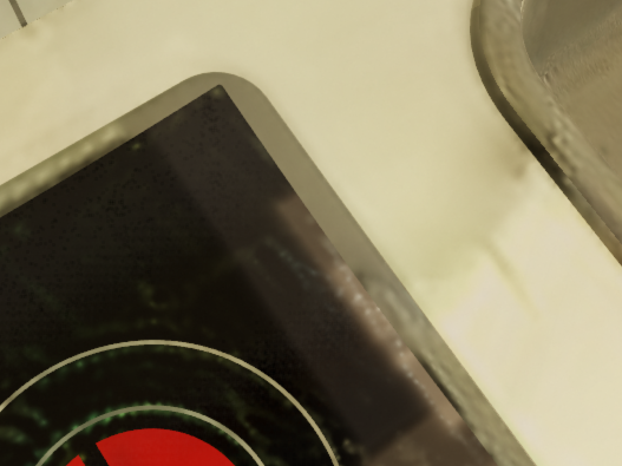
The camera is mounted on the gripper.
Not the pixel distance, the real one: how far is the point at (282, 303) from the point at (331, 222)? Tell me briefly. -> Around 2.4 cm.
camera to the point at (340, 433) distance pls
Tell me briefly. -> Close to 20.4 cm.
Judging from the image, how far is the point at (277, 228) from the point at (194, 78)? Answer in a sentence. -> That's roughly 4.5 cm.
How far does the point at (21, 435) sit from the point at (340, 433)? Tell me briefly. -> Roughly 7.1 cm in a straight line.
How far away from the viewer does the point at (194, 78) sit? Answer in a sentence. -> It's about 22.8 cm away.
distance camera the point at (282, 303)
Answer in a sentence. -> Its depth is about 21.2 cm.
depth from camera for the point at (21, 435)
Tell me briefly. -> Roughly 20.0 cm from the viewpoint.
